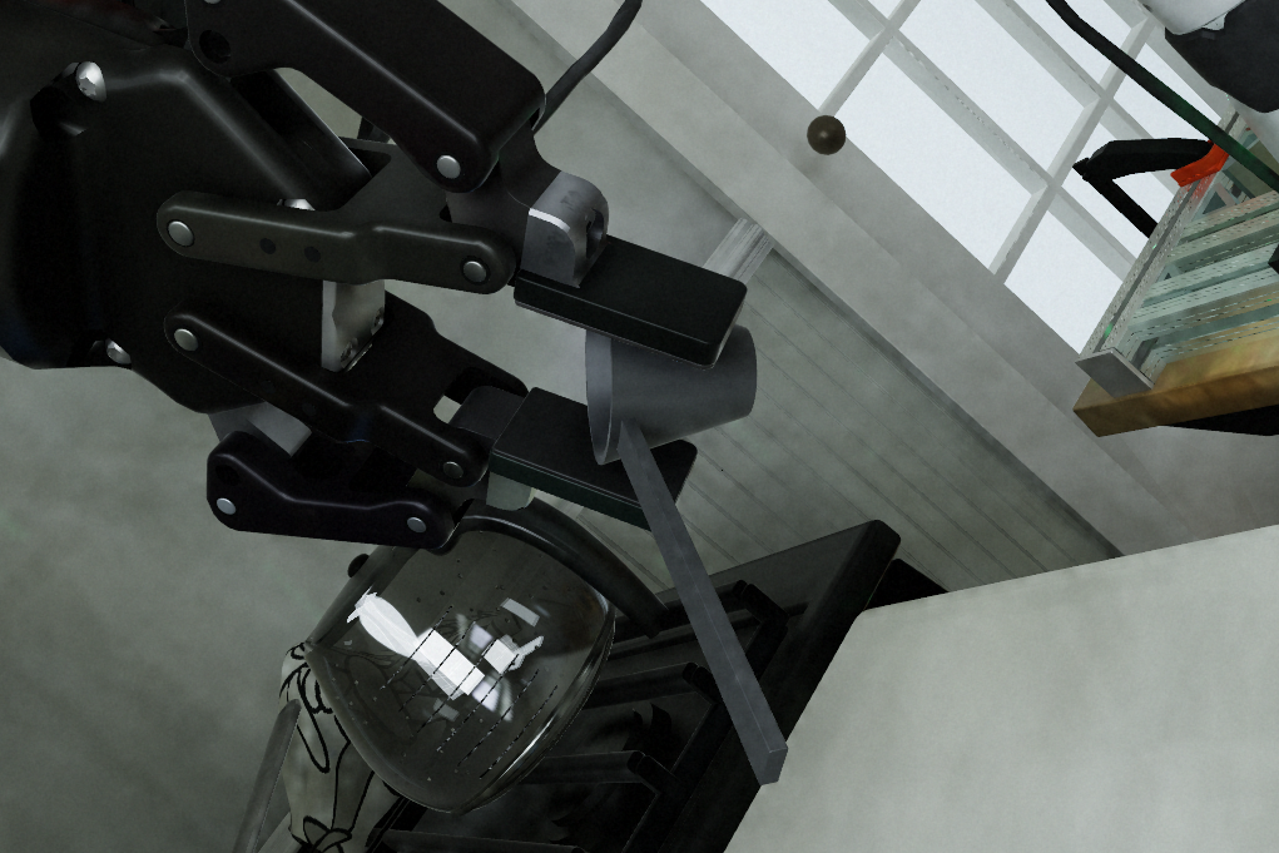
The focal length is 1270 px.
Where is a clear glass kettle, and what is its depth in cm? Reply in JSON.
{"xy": [414, 692], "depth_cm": 64.4}
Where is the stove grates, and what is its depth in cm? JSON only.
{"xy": [615, 765], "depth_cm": 58.6}
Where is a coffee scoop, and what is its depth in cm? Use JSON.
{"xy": [649, 383], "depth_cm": 23.3}
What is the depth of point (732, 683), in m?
0.190
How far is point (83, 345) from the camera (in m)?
0.268
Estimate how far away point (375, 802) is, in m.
0.875
